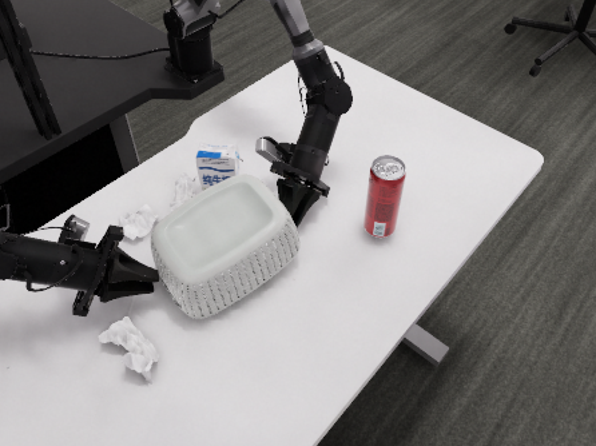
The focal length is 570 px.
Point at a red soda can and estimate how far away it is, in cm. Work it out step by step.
Pixel: (388, 207)
Endpoints: (367, 193), (400, 199)
Apparent span = √((400 − 367)² + (199 − 193)²) = 34 px
Physical span ≈ 5.2 cm
Distance from the camera = focal length × physical span / apparent span = 570 × 5.2 / 34 = 87.2 cm
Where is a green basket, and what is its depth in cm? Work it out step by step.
Pixel: (221, 239)
Endpoints: (163, 283), (282, 204)
Apparent span = √((282 − 163)² + (283 − 204)²) = 143 px
Physical span ≈ 20.6 cm
Distance from the camera = focal length × physical span / apparent span = 570 × 20.6 / 143 = 82.1 cm
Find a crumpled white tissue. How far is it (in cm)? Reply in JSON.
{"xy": [134, 230], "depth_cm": 93.4}
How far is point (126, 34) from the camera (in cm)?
133.5
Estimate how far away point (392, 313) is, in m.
0.856
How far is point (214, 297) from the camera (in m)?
0.802
